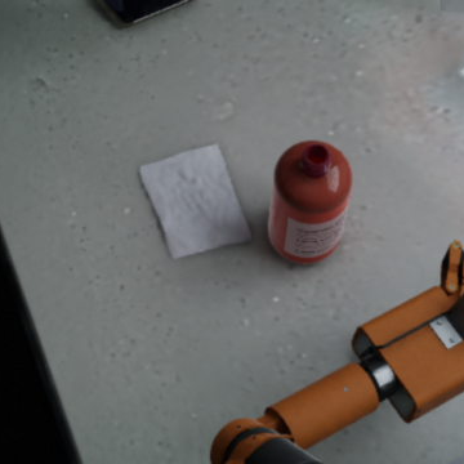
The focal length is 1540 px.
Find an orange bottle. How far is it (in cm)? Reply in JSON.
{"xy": [299, 212], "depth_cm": 133.3}
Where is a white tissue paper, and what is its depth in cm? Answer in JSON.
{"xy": [196, 177], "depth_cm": 145.3}
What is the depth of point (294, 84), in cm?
151.6
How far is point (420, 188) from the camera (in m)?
1.48
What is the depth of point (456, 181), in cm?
148.8
